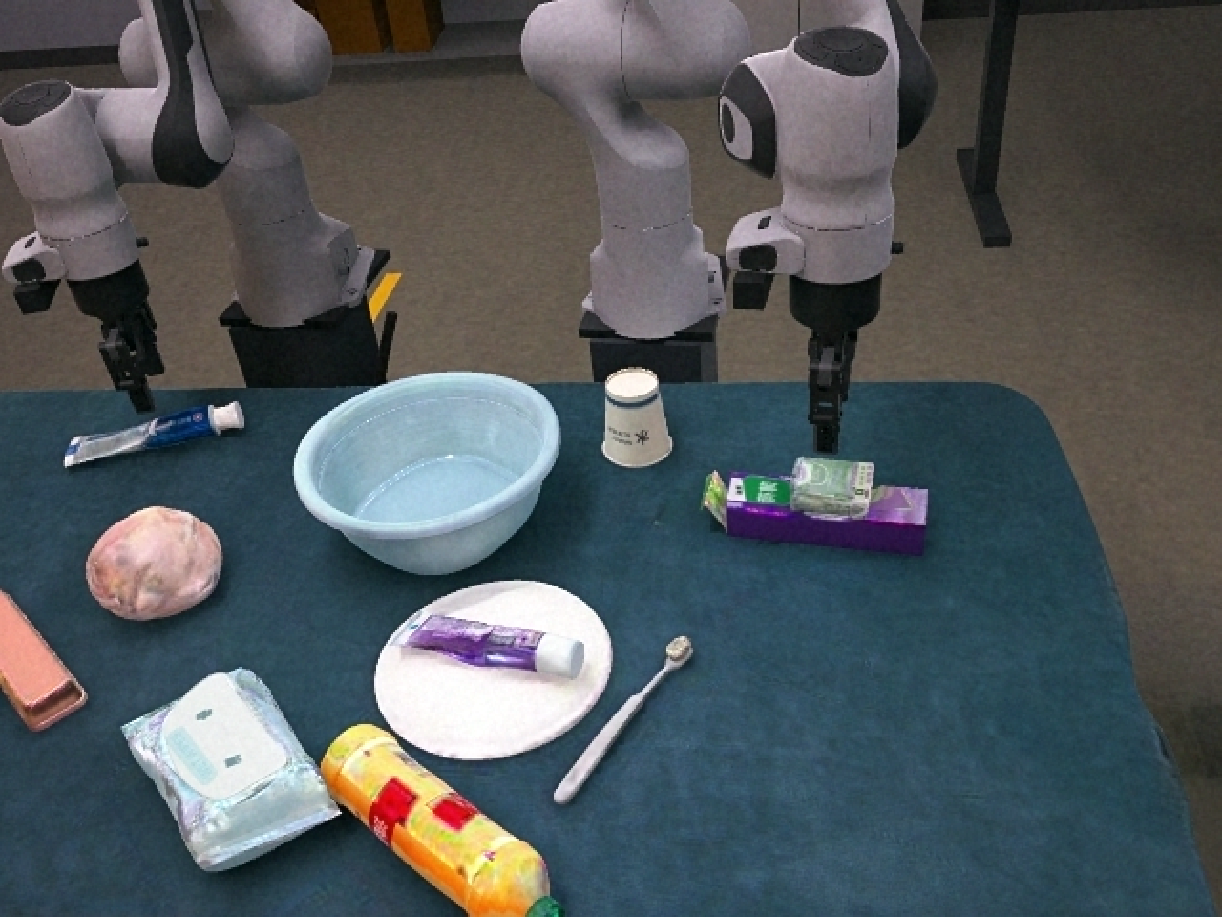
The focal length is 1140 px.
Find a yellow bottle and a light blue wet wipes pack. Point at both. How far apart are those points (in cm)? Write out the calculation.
Yellow bottle: at (411, 810), depth ≈ 82.4 cm
Light blue wet wipes pack: at (235, 810), depth ≈ 83.6 cm
Offset in the image plane ≈ 13.1 cm
Depth offset = 83.6 - 82.4 = 1.2 cm
Distance = sqrt(offset in the image plane^2 + depth offset^2) = sqrt(13.1^2 + 1.2^2) = 13.2 cm
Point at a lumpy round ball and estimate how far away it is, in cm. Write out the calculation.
Location: (174, 568)
Edges: (129, 516), (177, 612)
Apparent span = sqrt((177 - 129)^2 + (612 - 516)^2) = 107 px
Real span ≈ 10.1 cm
Depth = focal length * real span / apparent span = 1140 * 10.1 / 107 = 107.6 cm
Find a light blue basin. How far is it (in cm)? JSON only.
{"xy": [484, 457], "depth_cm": 123.9}
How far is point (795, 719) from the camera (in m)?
0.93
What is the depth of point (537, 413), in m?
1.16
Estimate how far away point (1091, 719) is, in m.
0.91
